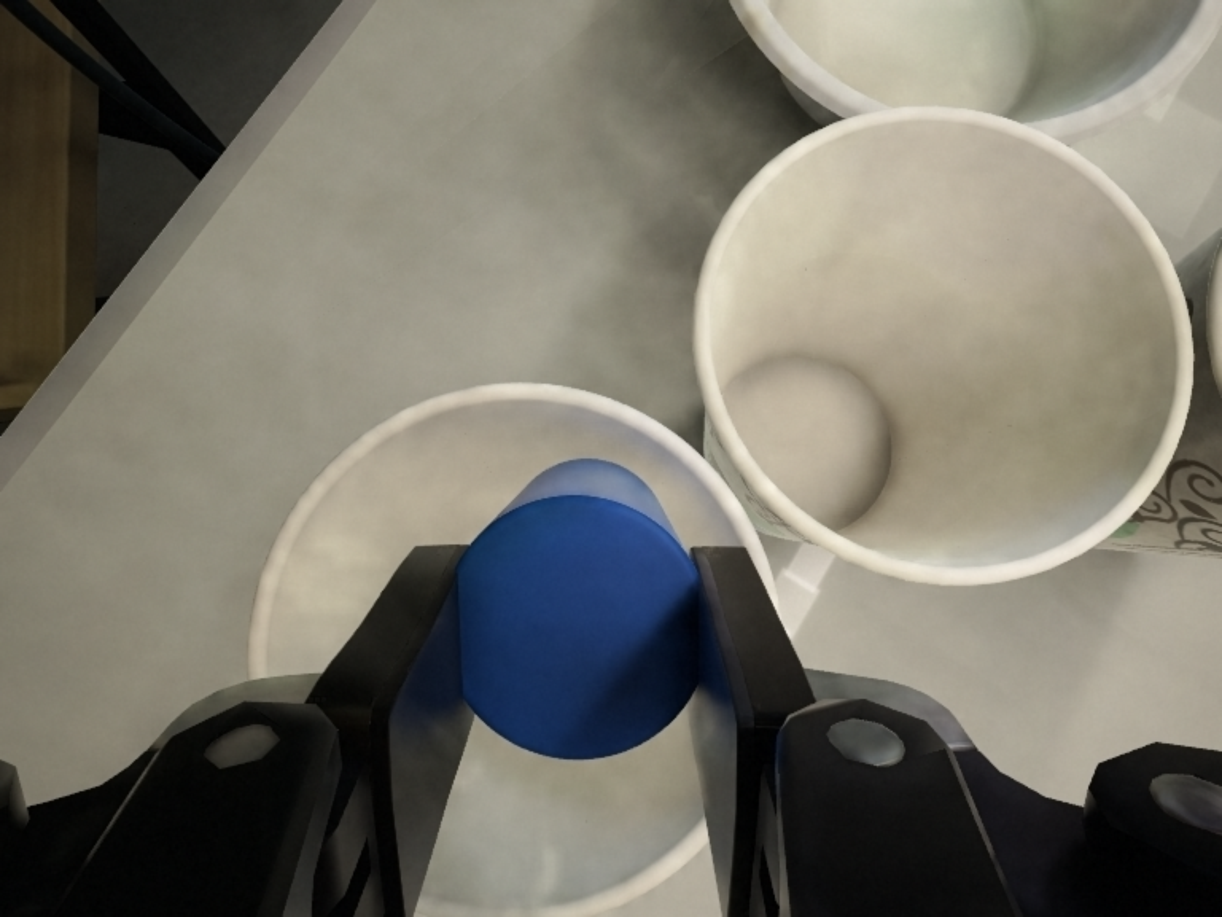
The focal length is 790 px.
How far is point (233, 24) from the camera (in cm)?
126.9
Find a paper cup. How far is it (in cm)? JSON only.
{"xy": [922, 293], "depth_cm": 20.0}
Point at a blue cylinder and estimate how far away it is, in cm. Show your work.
Location: (560, 636)
Endpoints: (460, 616), (698, 602)
Size in the image = √((698 - 460)² + (616 - 602)²) = 238 px
True size ≈ 2.6 cm
Distance = focal length · true size / size in the image = 790 · 2.6 / 238 = 8.6 cm
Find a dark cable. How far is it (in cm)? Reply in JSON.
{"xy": [148, 113], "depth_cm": 39.9}
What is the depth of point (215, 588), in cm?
24.6
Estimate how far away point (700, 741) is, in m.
0.09
